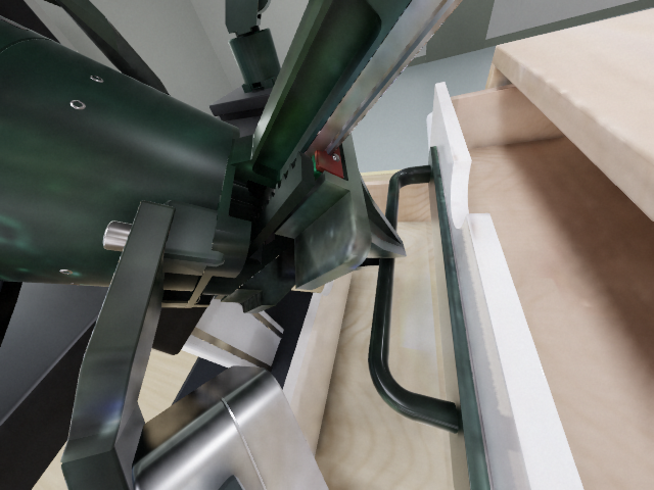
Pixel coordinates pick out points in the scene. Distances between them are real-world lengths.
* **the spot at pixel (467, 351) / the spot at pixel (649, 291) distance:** 109 mm
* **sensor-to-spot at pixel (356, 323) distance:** 225 mm
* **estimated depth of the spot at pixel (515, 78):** 139 mm
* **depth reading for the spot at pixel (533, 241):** 130 mm
